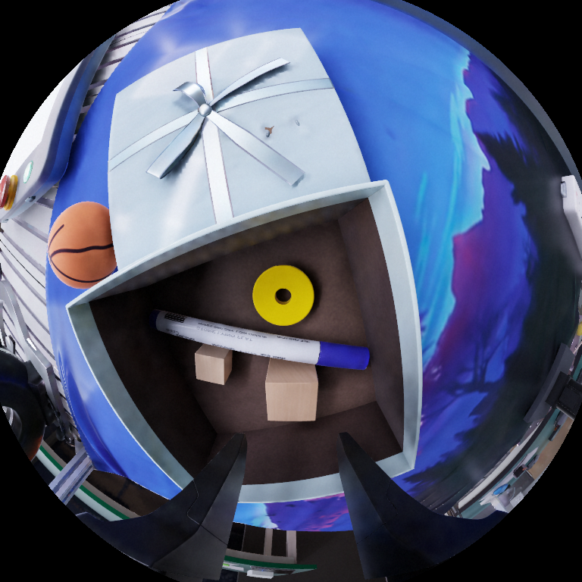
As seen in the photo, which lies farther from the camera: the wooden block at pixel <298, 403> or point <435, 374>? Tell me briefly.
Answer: Point <435, 374> is deeper.
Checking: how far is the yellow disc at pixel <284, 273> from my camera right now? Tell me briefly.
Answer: Looks like 12.2 centimeters.
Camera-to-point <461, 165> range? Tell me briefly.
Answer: 11.4 centimeters.
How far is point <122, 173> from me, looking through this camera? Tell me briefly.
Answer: Somewhere near 8.9 centimeters.
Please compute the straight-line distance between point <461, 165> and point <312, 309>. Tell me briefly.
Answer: Around 17.1 centimeters, point to point.
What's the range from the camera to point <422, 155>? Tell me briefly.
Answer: Around 11.5 centimeters.
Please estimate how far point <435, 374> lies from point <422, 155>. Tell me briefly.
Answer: Estimated: 17.6 centimeters.
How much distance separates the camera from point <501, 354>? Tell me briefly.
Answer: 14.5 centimeters from the camera.
